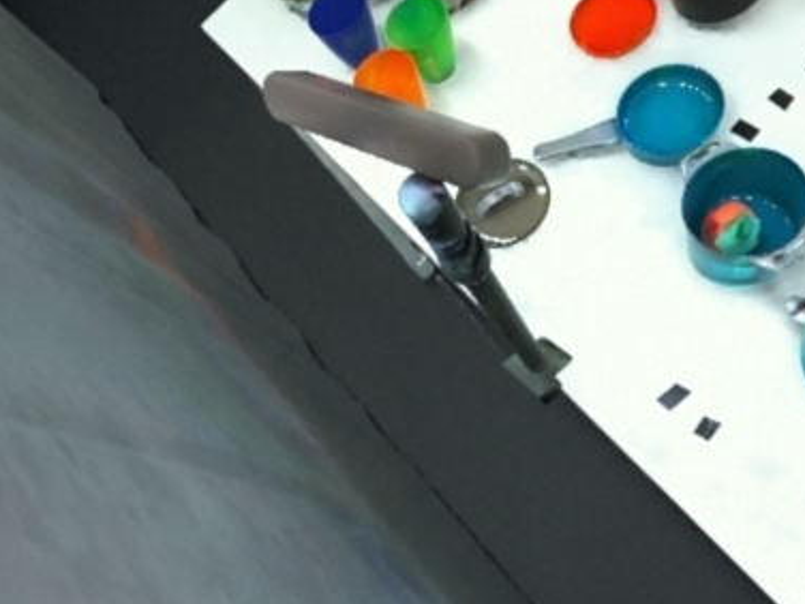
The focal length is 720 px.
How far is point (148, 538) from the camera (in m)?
0.481
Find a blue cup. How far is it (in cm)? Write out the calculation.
Location: (356, 31)
Edge pixels: (323, 43), (368, 6)
Size in pixels = sqrt((368 - 323)^2 + (43 - 6)^2) = 58 px
True size: about 7.0 cm
Distance from the camera = focal length * true size / size in pixels = 720 * 7.0 / 58 = 86.9 cm
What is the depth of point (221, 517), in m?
0.593
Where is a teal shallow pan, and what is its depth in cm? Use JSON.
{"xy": [694, 97], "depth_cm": 78.2}
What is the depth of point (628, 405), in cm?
71.3
